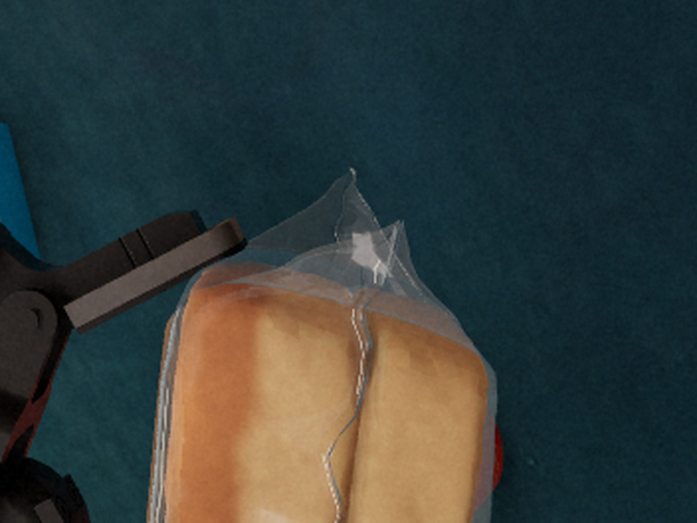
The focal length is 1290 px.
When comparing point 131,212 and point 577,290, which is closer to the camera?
point 577,290

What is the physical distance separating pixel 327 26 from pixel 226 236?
12.50 inches

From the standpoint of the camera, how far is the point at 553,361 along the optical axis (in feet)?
1.823

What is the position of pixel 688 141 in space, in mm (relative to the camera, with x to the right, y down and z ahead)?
(124, -44, 473)

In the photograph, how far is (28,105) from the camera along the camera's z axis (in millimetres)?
728

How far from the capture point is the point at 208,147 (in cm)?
64.4

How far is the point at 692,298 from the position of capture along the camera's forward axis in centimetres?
49.8

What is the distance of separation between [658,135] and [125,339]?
1.264 feet

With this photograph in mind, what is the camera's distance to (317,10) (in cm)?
56.2

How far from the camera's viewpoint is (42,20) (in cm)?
68.8

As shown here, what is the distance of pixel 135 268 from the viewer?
0.264 meters

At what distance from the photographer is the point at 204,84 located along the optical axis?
0.627 meters

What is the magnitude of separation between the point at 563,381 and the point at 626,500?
0.197ft

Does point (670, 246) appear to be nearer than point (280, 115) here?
Yes

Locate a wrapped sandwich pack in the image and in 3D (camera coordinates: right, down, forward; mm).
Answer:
(333, 466), at (-2, 32, 198)

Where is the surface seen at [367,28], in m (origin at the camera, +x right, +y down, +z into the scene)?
(0.008, -0.098, 0.548)

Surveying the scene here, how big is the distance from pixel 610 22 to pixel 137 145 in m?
0.292

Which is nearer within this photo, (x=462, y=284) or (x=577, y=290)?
(x=577, y=290)
